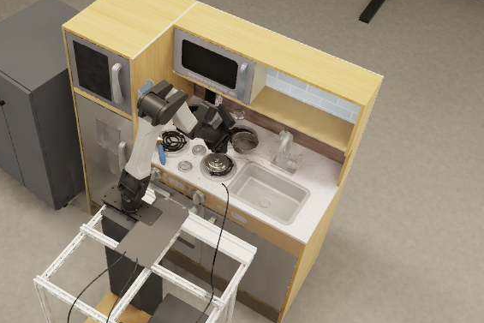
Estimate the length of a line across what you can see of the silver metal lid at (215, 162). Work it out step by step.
Actual size ≈ 8.6 cm
Opposite edges: (204, 162), (228, 162)
Size in pixels = 228 − 204 = 24 px
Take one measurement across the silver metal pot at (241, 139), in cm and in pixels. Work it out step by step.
Actual size ≈ 9.6 cm
Opposite edges: (232, 137), (256, 147)
Size in pixels = √((256 − 232)² + (147 − 137)²) = 26 px
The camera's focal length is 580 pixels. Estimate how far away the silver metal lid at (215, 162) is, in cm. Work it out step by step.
Depth = focal length × actual size / size in pixels = 580 × 8.6 / 24 = 207.8 cm
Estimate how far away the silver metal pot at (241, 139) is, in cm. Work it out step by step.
Depth = focal length × actual size / size in pixels = 580 × 9.6 / 26 = 214.2 cm
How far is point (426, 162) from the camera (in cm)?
299.9
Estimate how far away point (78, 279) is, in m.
2.433
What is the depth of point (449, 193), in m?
2.867
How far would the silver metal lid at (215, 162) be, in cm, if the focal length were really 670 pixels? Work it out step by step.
Depth = focal length × actual size / size in pixels = 670 × 8.6 / 24 = 240.1 cm
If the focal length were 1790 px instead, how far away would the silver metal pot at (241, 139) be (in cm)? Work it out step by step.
Depth = focal length × actual size / size in pixels = 1790 × 9.6 / 26 = 660.9 cm
